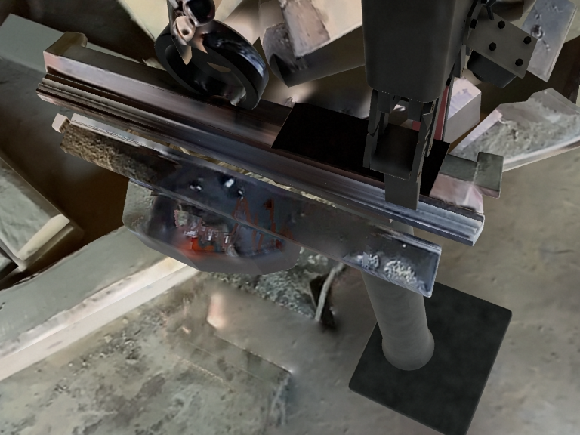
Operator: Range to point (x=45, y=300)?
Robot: About 165.4 cm.
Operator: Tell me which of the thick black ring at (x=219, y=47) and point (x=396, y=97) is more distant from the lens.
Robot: The thick black ring at (x=219, y=47).
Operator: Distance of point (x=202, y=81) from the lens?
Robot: About 59.6 cm.
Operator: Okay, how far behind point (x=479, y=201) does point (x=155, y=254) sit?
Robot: About 114.3 cm.
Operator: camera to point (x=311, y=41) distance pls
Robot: About 54.2 cm.
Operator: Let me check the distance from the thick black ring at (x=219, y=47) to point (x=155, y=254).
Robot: About 119.1 cm.
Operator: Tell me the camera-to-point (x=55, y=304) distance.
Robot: About 164.4 cm.
